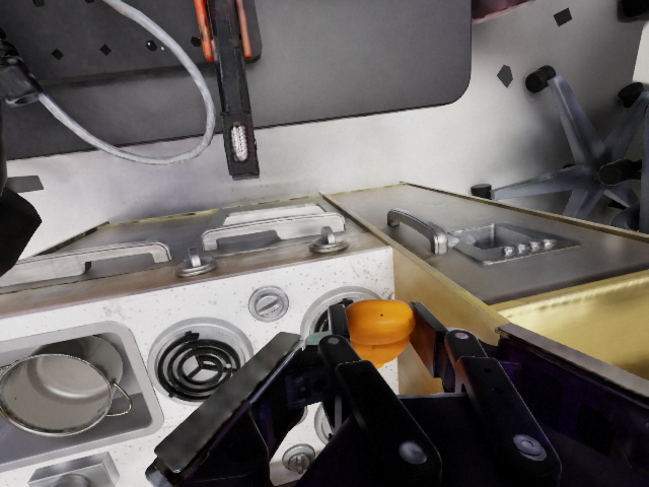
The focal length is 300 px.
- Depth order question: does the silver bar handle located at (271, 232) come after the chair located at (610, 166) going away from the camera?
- No
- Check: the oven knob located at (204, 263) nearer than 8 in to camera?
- No
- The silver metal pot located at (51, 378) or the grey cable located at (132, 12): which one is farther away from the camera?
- The silver metal pot
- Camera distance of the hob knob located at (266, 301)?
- About 15.5 in
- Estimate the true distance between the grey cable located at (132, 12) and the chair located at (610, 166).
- About 37.4 in
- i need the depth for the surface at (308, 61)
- About 8.2 in
